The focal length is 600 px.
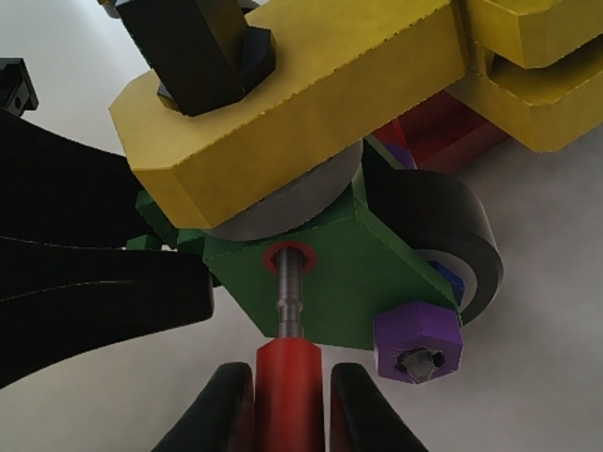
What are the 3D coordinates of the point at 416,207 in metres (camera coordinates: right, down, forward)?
(0.030, -0.005, 0.157)

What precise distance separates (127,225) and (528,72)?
119 millimetres

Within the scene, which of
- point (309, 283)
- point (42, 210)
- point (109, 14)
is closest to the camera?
point (309, 283)

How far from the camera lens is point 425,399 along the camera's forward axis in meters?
0.183

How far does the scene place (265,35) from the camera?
0.419 ft

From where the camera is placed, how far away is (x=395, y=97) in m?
0.126

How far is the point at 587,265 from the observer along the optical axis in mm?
192

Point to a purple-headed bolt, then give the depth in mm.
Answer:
[422, 358], 153 mm

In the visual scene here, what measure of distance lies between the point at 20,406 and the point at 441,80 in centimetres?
21.8

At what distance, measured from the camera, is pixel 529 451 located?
162 millimetres

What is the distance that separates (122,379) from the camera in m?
0.238

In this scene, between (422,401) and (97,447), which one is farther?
(97,447)

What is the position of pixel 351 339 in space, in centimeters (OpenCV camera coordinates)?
(1.4, 3.2, 16.8)

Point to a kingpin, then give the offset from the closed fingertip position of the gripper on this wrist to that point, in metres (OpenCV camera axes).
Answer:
(189,52), offset (-0.019, -0.067, -0.002)

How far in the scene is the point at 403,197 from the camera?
160 mm

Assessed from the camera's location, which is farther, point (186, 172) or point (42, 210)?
point (42, 210)

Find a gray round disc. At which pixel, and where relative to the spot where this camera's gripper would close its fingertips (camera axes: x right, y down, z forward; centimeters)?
[338, 173], offset (1.0, -4.6, 1.7)

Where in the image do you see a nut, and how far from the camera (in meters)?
(420, 330), 0.148 meters

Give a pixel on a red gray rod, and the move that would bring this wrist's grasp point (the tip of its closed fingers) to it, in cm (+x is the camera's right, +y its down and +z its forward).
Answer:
[300,399], offset (0.2, -0.2, -0.6)

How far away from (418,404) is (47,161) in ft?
0.423

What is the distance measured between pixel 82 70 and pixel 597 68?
438mm

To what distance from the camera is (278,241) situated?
137mm
